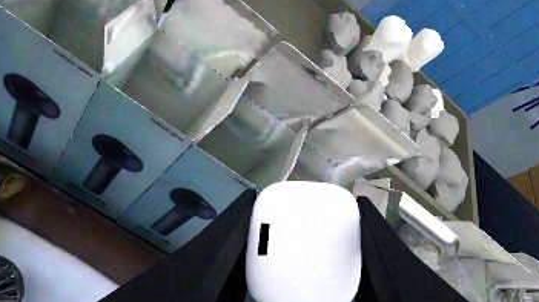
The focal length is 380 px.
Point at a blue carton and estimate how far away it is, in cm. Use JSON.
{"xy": [143, 137], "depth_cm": 26.5}
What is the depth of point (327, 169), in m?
0.340
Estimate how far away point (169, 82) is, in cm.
32.0
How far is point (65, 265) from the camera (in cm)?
31.0
